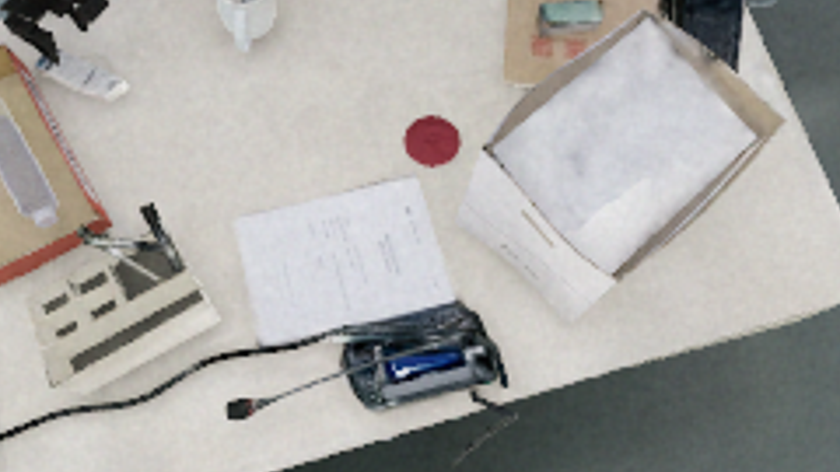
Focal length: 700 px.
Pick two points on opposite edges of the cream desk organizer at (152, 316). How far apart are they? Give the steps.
Real size ~ 22.9 cm
Edges: (42, 353), (193, 272)
Apparent size = sqrt((193 - 42)**2 + (353 - 272)**2) = 171 px
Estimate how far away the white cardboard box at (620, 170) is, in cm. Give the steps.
Real size ~ 27.0 cm
Edges: (535, 85), (682, 232)
Apparent size = sqrt((682 - 535)**2 + (232 - 85)**2) = 208 px
Distance from the camera = focal length * real size / apparent size = 700 * 27.0 / 208 = 90.9 cm
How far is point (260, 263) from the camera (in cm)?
106.6
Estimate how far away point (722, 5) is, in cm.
114.4
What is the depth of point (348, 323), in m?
1.044
